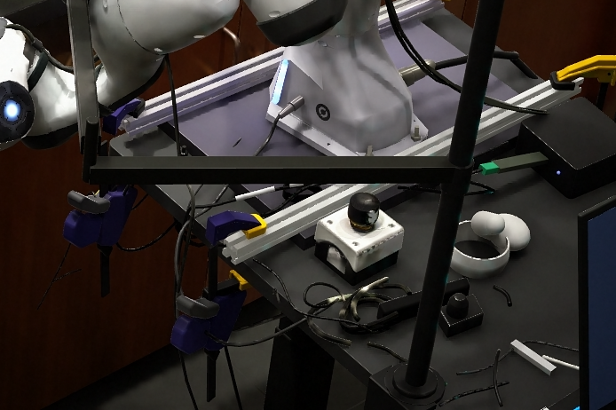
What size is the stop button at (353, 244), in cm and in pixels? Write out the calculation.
Real size ~ 9.7 cm
Edges: (328, 266), (388, 215)
Apparent size = sqrt((388 - 328)**2 + (266 - 215)**2) = 79 px
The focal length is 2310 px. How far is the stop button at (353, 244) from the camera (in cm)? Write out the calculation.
Distance from the camera = focal length * real size / apparent size = 2310 * 9.7 / 79 = 283.6 cm
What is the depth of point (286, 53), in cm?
298.0
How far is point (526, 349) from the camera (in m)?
2.742
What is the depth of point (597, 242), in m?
2.442
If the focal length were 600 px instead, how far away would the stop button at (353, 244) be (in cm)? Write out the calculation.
Distance from the camera = focal length * real size / apparent size = 600 * 9.7 / 79 = 73.7 cm
